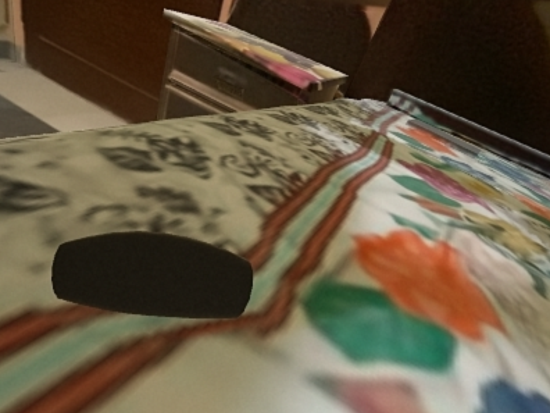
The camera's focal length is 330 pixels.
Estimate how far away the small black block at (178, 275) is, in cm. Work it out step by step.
True span ≈ 6.8 cm
Opposite edges: (52, 265), (252, 282)
Apparent span = √((252 − 52)² + (282 − 265)²) = 201 px
Distance from the camera = focal length × true span ÷ apparent span = 330 × 6.8 ÷ 201 = 11.2 cm
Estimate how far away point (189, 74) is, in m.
0.833
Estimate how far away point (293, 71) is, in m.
0.708
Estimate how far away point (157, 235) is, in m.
0.119
